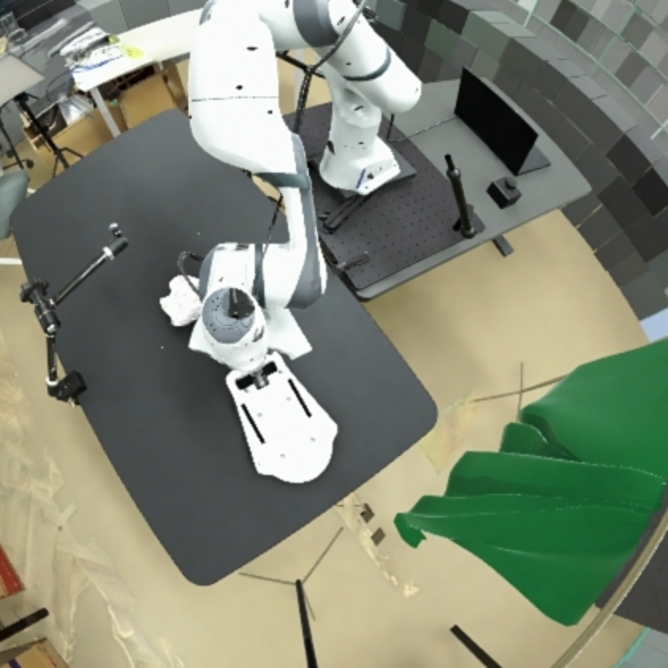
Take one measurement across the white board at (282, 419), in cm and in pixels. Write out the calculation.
True size ≈ 16.4 cm
Edge pixels: (246, 436), (318, 403)
Apparent size = √((318 − 246)² + (436 − 403)²) = 79 px
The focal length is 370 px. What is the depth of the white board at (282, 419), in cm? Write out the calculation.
Distance = focal length × true size / apparent size = 370 × 16.4 / 79 = 76.8 cm
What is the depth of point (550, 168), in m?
0.986
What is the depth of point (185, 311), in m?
0.806
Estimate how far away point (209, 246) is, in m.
0.893
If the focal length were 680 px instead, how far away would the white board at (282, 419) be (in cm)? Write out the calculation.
Distance = focal length × true size / apparent size = 680 × 16.4 / 79 = 141.2 cm
